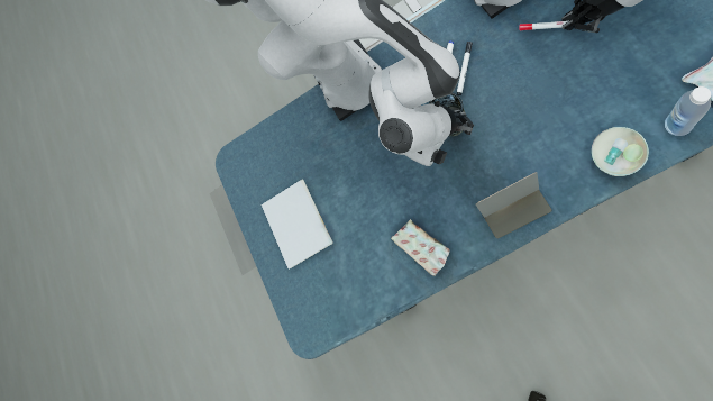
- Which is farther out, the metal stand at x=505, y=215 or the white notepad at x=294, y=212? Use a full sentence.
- Given the metal stand at x=505, y=215 and the white notepad at x=294, y=212, the farther one from the lens is the white notepad.
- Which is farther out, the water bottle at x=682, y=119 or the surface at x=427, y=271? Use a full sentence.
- Given the water bottle at x=682, y=119 and the surface at x=427, y=271, the farther one from the lens is the surface at x=427, y=271.
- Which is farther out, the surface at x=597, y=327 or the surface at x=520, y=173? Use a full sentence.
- Given the surface at x=597, y=327 and the surface at x=520, y=173, the farther one from the lens is the surface at x=597, y=327.
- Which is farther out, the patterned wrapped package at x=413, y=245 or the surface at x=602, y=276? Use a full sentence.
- Given the patterned wrapped package at x=413, y=245 and the surface at x=602, y=276, the farther one from the lens is the surface at x=602, y=276.
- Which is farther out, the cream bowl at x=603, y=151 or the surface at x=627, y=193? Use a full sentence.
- Given the cream bowl at x=603, y=151 and the surface at x=627, y=193, the farther one from the lens is the surface at x=627, y=193.
